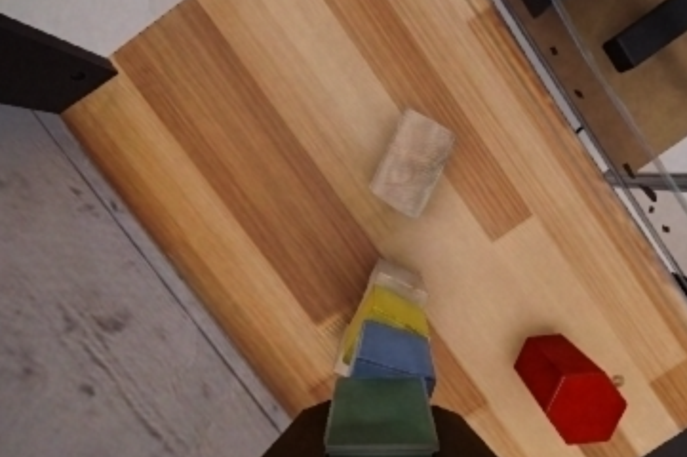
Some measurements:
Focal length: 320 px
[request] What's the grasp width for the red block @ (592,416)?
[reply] That'd be about 3.6 cm.
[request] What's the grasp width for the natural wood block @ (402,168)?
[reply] That'd be about 3.1 cm.
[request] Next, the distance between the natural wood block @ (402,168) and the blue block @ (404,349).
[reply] Approximately 8.3 cm.
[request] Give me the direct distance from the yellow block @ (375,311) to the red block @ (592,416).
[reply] I get 12.9 cm.
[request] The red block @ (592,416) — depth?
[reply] 16.0 cm or so.
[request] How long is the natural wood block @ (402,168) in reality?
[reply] Approximately 4.8 cm.
